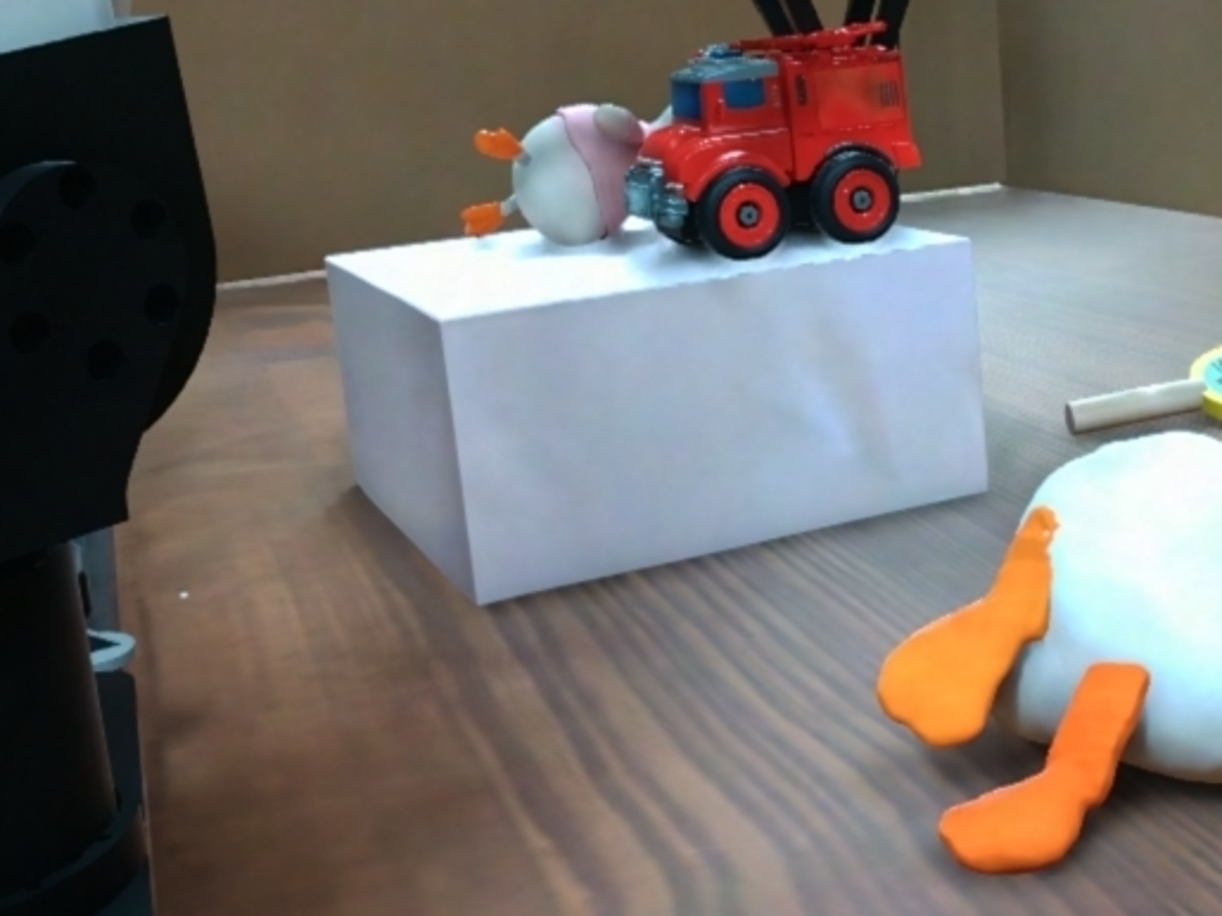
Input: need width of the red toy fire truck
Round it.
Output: It measures about 4 inches.
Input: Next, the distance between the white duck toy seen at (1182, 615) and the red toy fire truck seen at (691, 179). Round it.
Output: Estimated: 11 inches.
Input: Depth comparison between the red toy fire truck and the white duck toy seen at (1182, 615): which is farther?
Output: The red toy fire truck is the farther one.
